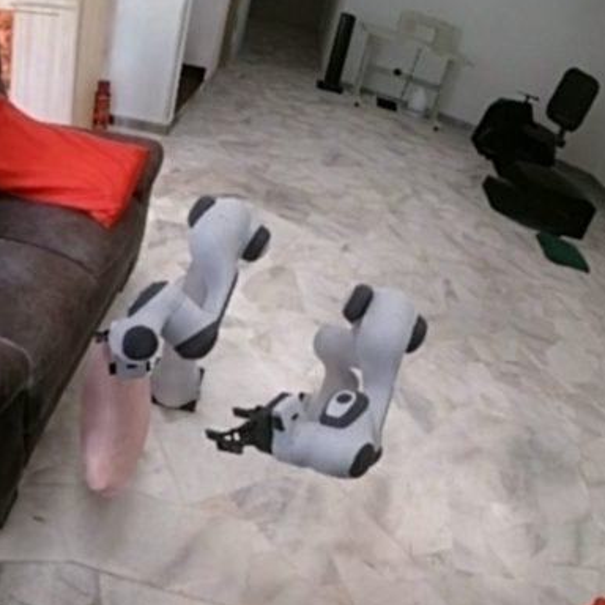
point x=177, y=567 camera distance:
1.4 m
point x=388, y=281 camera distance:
3.0 m
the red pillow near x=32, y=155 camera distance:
1.8 m
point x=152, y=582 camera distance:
1.4 m
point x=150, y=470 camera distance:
1.7 m
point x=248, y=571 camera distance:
1.5 m
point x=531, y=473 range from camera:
2.1 m
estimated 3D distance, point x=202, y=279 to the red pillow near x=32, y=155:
0.7 m
